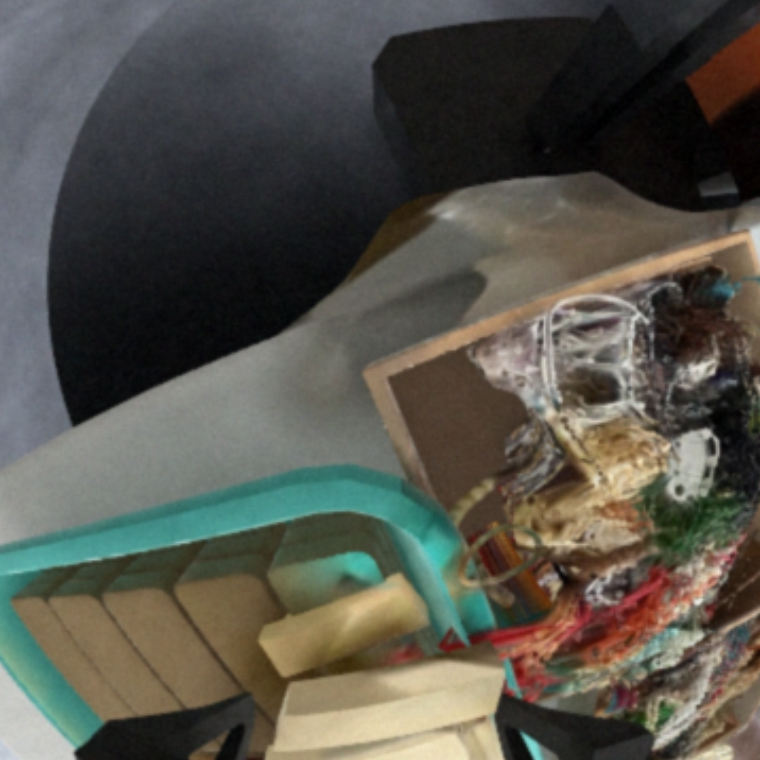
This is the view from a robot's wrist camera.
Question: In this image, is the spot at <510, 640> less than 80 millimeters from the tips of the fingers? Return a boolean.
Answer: True

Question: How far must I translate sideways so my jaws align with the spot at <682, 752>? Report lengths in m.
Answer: right 0.301

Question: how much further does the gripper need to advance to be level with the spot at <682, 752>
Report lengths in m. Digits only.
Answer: 0.107

